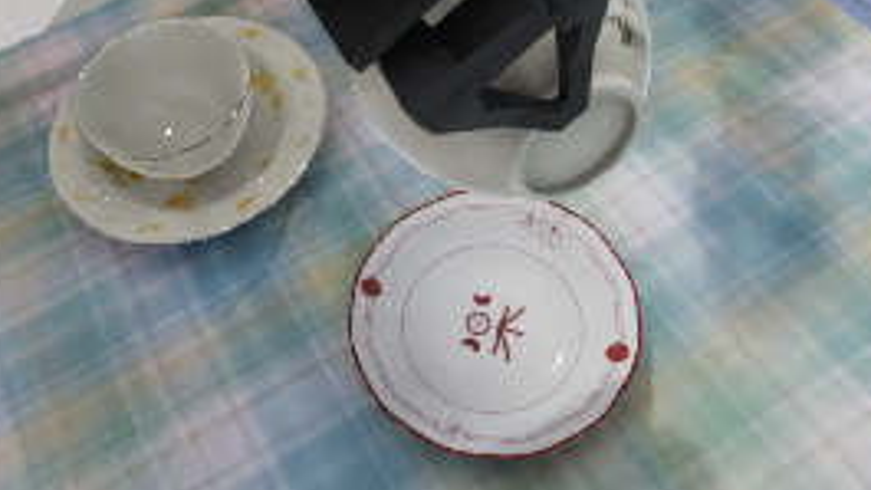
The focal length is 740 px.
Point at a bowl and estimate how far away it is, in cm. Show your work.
Pixel: (129, 110)
Opposite edges: (72, 98), (248, 98)
Size in the image = 248 − 72 = 176 px
Real size ≈ 12.5 cm
Depth = focal length × real size ÷ size in the image = 740 × 12.5 ÷ 176 = 52.6 cm
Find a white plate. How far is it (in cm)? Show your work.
Pixel: (461, 333)
Opposite edges: (348, 325), (640, 325)
Size in the image = 640 − 348 = 292 px
Real size ≈ 18.2 cm
Depth = focal length × real size ÷ size in the image = 740 × 18.2 ÷ 292 = 46.1 cm
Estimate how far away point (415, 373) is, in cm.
47.4
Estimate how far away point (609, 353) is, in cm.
45.5
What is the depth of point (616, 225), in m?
0.53
